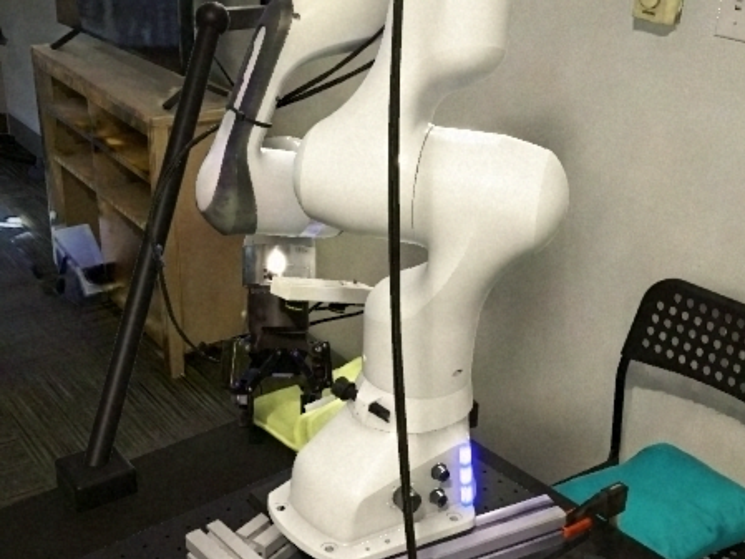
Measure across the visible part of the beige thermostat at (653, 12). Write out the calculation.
Real size ≈ 7.9 cm
Edges: (632, 12), (681, 12)
Apparent size = 681 − 632 = 49 px
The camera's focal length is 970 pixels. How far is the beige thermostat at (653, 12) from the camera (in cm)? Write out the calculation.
Depth = focal length × real size ÷ apparent size = 970 × 7.9 ÷ 49 = 156.4 cm
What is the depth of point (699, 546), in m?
1.408
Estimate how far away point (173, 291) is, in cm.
261.7
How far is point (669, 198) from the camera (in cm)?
168.0
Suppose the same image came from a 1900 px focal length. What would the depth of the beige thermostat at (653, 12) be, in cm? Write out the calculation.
Depth = focal length × real size ÷ apparent size = 1900 × 7.9 ÷ 49 = 306.3 cm
